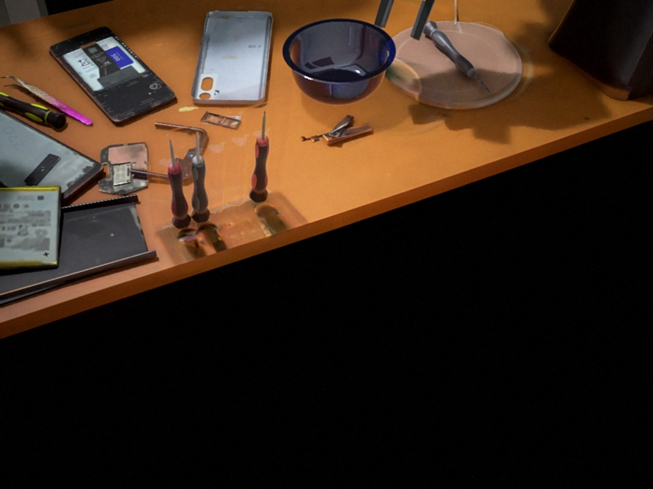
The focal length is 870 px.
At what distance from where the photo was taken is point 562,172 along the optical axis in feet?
3.114

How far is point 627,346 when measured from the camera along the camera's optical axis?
1.369 meters

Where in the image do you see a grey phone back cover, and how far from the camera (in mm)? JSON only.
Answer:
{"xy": [242, 50], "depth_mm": 1001}

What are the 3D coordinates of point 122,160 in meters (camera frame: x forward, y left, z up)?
(0.872, 0.205, 0.085)

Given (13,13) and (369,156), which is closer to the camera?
(369,156)

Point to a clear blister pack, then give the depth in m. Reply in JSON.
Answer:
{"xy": [227, 152], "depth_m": 0.745}

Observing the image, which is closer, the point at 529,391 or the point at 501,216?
the point at 501,216

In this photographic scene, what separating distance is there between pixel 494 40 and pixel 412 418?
52.5 cm

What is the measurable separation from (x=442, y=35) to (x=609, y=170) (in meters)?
0.244

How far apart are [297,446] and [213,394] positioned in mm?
213

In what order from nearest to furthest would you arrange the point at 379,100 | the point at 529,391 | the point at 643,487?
1. the point at 379,100
2. the point at 529,391
3. the point at 643,487

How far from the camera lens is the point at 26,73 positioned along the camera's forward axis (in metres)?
0.972

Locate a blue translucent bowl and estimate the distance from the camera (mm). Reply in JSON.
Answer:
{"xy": [314, 57], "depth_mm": 971}

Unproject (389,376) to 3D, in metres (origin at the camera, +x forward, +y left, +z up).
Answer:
(1.100, -0.080, -0.168)

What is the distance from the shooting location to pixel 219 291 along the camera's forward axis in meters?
0.836

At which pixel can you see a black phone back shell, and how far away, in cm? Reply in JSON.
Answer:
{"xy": [119, 229], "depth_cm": 80.8}

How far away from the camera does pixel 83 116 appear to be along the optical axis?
917 mm

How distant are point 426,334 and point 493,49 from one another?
34.9 cm

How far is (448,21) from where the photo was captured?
104.6 cm

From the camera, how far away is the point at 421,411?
121.0cm

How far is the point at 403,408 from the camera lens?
46.38 inches
